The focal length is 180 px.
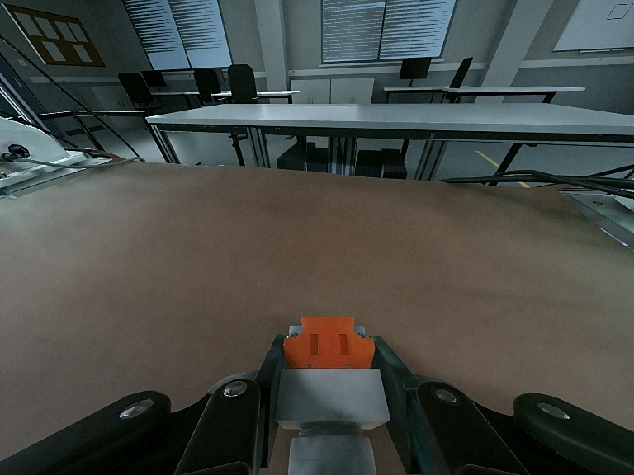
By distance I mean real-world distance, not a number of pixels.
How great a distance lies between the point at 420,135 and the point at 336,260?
870 mm

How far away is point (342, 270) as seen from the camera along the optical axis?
0.586ft

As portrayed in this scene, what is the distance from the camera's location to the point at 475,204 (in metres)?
0.264

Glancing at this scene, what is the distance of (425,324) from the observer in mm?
138

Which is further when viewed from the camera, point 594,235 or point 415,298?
point 594,235

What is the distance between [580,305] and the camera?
14.7 cm

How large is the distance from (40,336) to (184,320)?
10.4 centimetres

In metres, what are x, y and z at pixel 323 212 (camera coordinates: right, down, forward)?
(0.009, -0.035, 0.259)

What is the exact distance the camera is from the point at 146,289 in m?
0.168

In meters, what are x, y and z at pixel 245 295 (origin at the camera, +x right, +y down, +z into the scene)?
(-0.062, 0.050, 0.160)

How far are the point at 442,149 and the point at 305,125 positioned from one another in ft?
2.050

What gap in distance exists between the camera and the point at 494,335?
0.431 feet

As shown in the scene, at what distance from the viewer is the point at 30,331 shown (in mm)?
141

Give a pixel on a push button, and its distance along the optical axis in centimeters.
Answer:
(320,359), 7.1 centimeters

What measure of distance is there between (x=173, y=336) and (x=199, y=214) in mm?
174

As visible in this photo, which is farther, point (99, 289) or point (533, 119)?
point (533, 119)

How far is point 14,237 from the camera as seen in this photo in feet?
0.760
